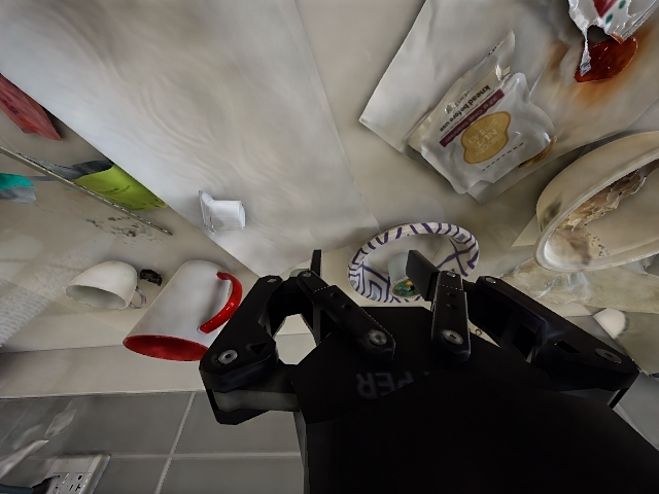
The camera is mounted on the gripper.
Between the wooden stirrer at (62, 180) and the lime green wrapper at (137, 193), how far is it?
Close to 4.5 centimetres.

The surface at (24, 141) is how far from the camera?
It's 17.2 centimetres away.

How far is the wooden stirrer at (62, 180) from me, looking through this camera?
About 16.7 centimetres from the camera.

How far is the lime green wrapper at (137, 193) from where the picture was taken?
19.2 centimetres from the camera.

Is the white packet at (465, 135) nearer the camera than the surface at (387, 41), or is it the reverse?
The surface at (387, 41) is closest.

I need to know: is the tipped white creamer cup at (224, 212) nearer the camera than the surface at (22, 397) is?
yes

